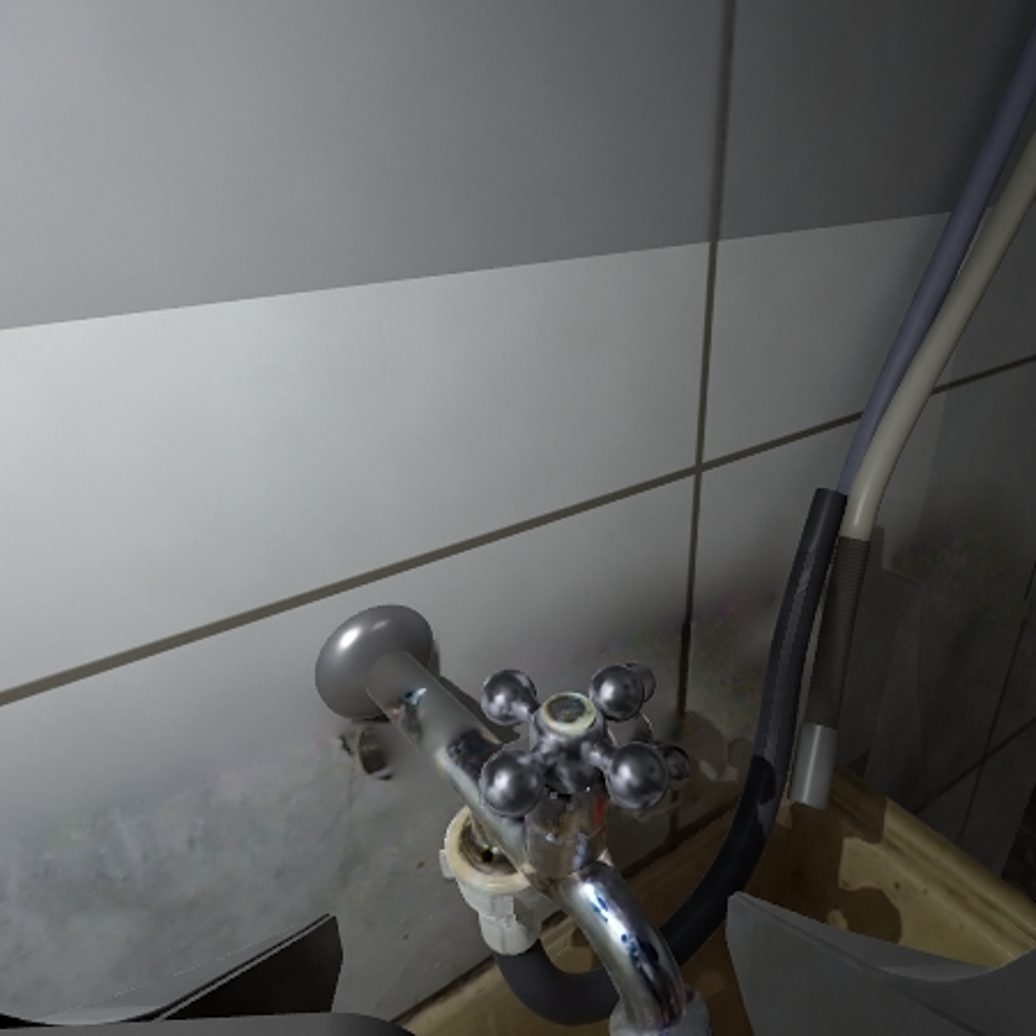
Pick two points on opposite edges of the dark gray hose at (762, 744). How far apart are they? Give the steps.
Real size ~ 22.4 cm
Edge pixels: (684, 964), (842, 523)
Size in the image = sqrt((842 - 684)**2 + (964 - 523)**2) = 468 px
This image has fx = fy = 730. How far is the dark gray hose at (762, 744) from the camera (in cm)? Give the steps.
Depth = focal length * real size / size in the image = 730 * 22.4 / 468 = 34.9 cm
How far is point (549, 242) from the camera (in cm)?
27.7
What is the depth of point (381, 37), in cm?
22.1
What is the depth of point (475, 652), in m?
0.327
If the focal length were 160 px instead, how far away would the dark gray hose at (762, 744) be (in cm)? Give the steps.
Depth = focal length * real size / size in the image = 160 * 22.4 / 468 = 7.7 cm
